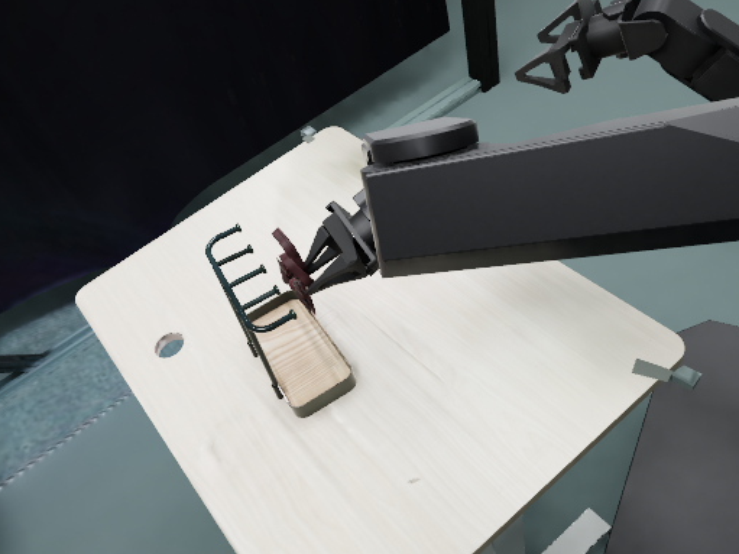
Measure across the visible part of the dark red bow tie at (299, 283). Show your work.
Physical size ≈ 12.5 cm
Edge pixels: (273, 230), (315, 314)
Size in the image = √((315 − 273)² + (314 − 230)²) = 94 px
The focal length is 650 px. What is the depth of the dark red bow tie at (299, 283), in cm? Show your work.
Distance from the camera = focal length × physical size ÷ size in the image = 650 × 12.5 ÷ 94 = 86.4 cm
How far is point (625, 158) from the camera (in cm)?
40.4
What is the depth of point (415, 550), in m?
0.742
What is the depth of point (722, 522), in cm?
106.3
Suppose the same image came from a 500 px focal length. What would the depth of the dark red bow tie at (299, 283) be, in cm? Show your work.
Distance from the camera = focal length × physical size ÷ size in the image = 500 × 12.5 ÷ 94 = 66.5 cm
